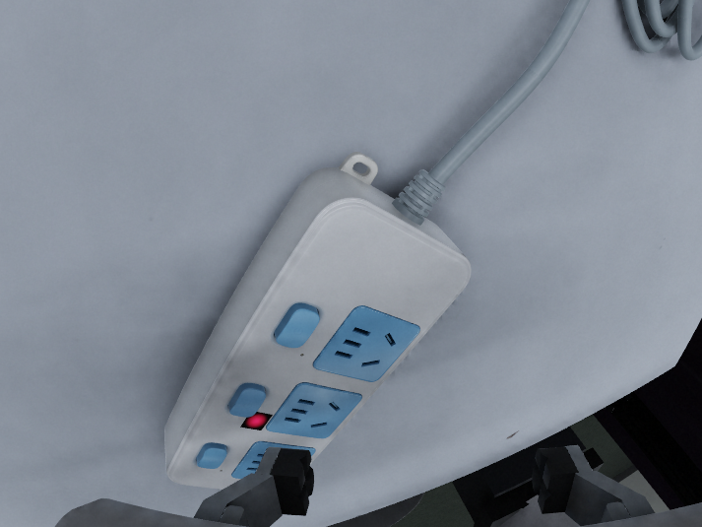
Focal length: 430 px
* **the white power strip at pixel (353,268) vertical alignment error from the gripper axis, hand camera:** Up: 0.065 meters
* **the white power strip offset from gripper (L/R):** Left: 0.023 meters
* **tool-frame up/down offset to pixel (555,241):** Up: 0.061 meters
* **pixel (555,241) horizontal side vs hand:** Right
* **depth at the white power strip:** 0.144 meters
